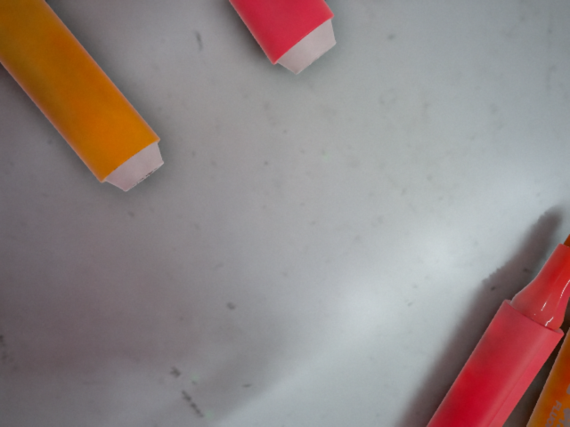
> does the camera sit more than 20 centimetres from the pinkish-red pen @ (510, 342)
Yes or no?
No
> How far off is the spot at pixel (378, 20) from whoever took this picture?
10.1 centimetres
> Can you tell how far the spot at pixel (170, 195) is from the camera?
10.9 centimetres
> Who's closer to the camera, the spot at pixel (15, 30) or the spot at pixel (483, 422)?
The spot at pixel (15, 30)
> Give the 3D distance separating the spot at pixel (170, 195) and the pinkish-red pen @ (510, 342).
9.3 centimetres
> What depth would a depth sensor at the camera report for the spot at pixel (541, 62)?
10.5 centimetres
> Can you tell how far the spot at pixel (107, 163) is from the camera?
9.0 centimetres
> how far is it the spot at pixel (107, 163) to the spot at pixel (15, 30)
3.0 centimetres
